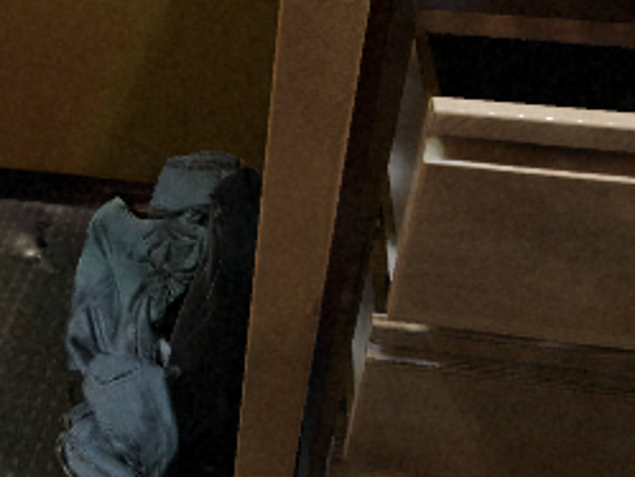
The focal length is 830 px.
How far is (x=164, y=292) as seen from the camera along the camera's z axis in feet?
4.25

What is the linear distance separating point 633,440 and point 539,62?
1.183 feet

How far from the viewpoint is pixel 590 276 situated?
0.68 metres

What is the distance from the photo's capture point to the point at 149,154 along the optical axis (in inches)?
59.43

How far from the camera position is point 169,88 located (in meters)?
1.42

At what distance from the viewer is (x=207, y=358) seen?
1108 millimetres

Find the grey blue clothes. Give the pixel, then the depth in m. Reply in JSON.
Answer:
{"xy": [121, 409], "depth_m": 1.152}

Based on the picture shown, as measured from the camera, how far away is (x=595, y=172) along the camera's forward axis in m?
0.62

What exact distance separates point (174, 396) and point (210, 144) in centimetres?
51.3

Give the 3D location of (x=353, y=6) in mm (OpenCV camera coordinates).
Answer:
(24, -166, 597)

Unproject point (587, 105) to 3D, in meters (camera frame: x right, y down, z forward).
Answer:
(0.226, -0.116, 0.767)

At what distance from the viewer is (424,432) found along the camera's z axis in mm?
867

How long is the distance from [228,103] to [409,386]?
0.76m

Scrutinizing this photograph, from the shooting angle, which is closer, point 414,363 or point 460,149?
point 460,149

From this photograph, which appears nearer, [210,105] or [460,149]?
[460,149]

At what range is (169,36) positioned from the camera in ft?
4.46

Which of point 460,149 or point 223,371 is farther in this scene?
point 223,371

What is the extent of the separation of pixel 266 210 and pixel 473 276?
0.560 feet
